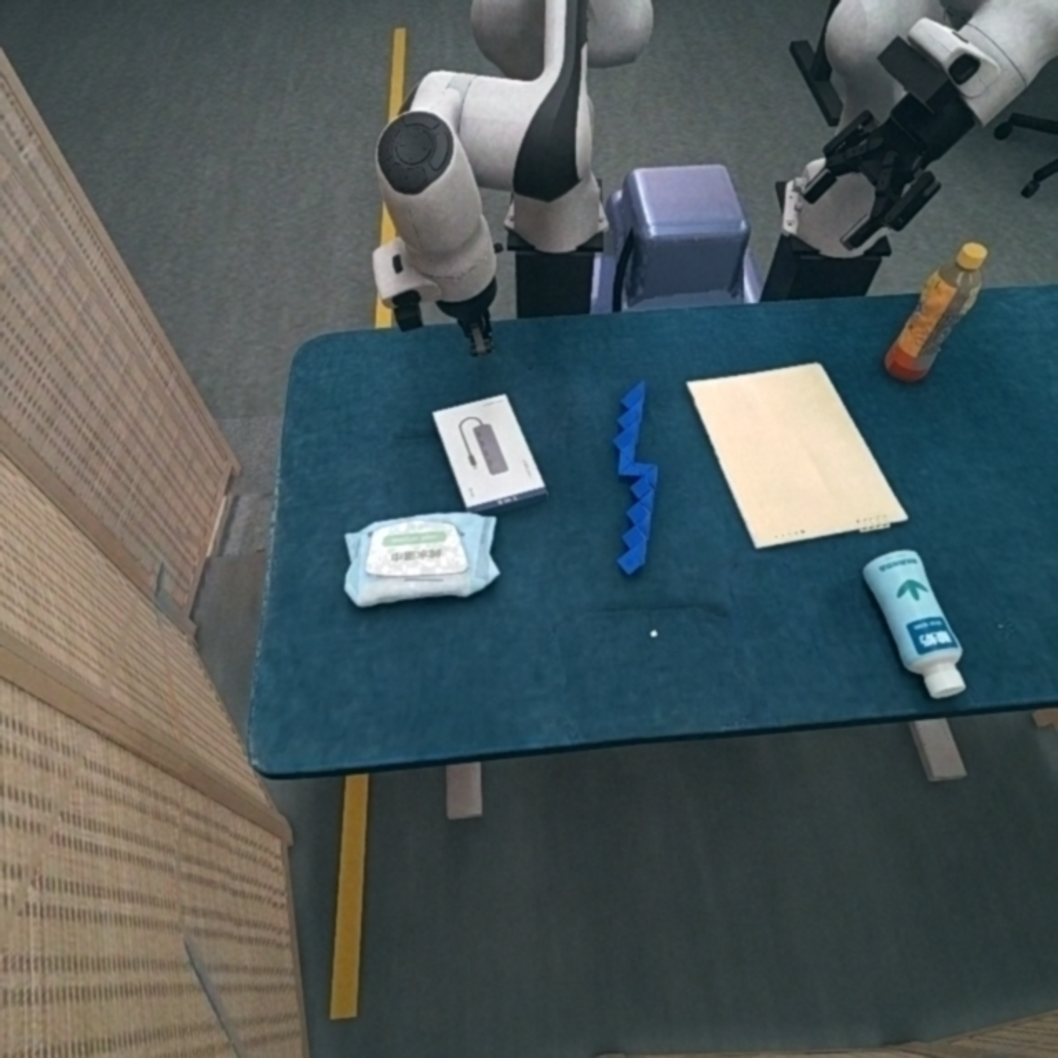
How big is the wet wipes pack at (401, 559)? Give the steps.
Actual size ≈ 17.5 cm
Edge pixels: (350, 565), (488, 551)
Apparent size = √((488 - 350)² + (565 - 551)²) = 139 px
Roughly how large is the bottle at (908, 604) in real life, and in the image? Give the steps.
Actual size ≈ 14.6 cm
Edge pixels: (885, 554), (939, 671)
Apparent size = √((939 - 885)² + (671 - 554)²) = 129 px
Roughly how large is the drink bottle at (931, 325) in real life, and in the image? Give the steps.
Actual size ≈ 18.5 cm
Edge pixels: (902, 379), (963, 267)
Apparent size = √((963 - 902)² + (379 - 267)²) = 128 px
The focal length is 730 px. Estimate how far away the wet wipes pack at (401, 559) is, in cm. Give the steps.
Distance from the camera = focal length · actual size / apparent size = 730 · 17.5 / 139 = 91.9 cm
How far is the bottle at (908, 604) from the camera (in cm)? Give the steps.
Distance from the camera = focal length · actual size / apparent size = 730 · 14.6 / 129 = 82.6 cm
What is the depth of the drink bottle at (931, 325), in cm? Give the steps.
Distance from the camera = focal length · actual size / apparent size = 730 · 18.5 / 128 = 105.5 cm
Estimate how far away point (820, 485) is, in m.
1.012
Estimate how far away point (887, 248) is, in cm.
127.7
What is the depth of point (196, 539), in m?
1.727
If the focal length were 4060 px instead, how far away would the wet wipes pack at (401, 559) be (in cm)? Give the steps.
Distance from the camera = focal length · actual size / apparent size = 4060 · 17.5 / 139 = 511.2 cm
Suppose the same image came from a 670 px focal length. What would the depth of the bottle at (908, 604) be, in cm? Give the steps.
Distance from the camera = focal length · actual size / apparent size = 670 · 14.6 / 129 = 75.8 cm
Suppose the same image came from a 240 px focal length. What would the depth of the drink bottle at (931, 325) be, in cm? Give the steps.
Distance from the camera = focal length · actual size / apparent size = 240 · 18.5 / 128 = 34.7 cm
